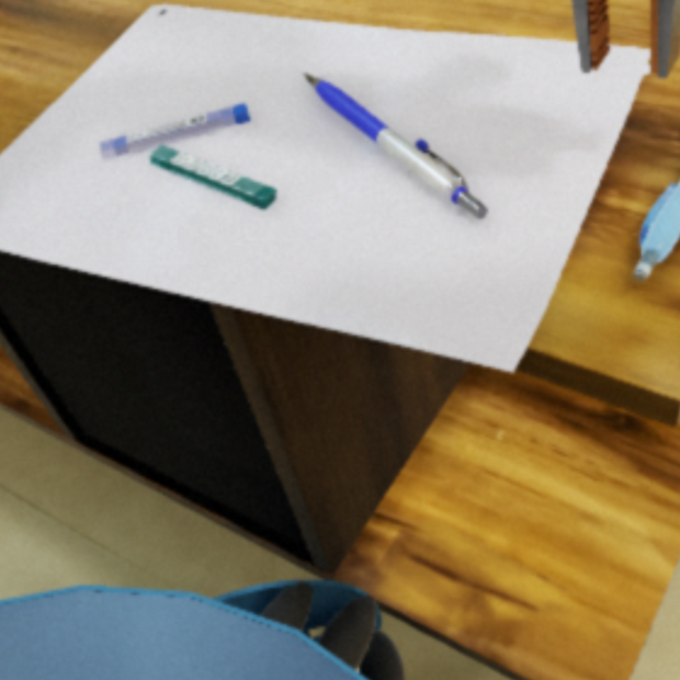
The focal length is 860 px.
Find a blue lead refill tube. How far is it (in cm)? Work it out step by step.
Pixel: (161, 132)
Edges: (100, 151), (232, 116)
Size in the image = sqrt((232 - 100)**2 + (151 - 116)**2) = 137 px
Real size ~ 6.8 cm
Distance from the camera = focal length * real size / size in the image = 860 * 6.8 / 137 = 42.7 cm
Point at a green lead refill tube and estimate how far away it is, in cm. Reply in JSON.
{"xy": [185, 166], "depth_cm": 40.9}
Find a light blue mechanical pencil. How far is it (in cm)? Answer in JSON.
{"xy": [673, 202], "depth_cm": 34.0}
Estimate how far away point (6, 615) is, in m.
0.478
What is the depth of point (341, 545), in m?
0.635
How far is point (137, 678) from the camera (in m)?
0.444
